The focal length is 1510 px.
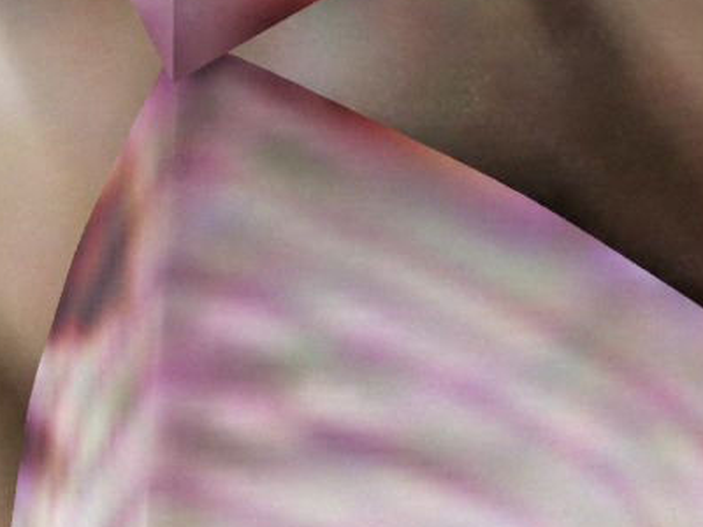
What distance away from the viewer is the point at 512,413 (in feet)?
0.301

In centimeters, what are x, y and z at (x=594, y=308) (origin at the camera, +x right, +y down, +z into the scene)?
(1.5, 0.3, 9.3)

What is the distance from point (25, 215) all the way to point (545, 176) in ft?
0.131

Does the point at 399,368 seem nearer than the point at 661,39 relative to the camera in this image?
Yes

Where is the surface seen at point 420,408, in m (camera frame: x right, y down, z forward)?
(0.004, 0.009, 0.089)

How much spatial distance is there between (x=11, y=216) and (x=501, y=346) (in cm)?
4.5

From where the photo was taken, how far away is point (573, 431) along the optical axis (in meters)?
0.093

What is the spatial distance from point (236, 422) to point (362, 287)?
0.011 meters

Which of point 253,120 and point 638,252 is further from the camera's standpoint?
point 638,252

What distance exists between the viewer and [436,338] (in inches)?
3.51

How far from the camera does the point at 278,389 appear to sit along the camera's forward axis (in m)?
0.085

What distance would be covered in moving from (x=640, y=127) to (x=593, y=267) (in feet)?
0.084

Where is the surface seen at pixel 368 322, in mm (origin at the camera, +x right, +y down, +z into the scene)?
(1, 3, 87)

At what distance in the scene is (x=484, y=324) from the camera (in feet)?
0.296

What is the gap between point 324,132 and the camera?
8.5cm

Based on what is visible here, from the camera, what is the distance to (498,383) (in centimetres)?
9.1

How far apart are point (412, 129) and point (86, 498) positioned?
0.132 feet

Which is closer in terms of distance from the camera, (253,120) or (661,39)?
(253,120)

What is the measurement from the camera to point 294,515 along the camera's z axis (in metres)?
0.086

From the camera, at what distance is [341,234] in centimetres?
8.6
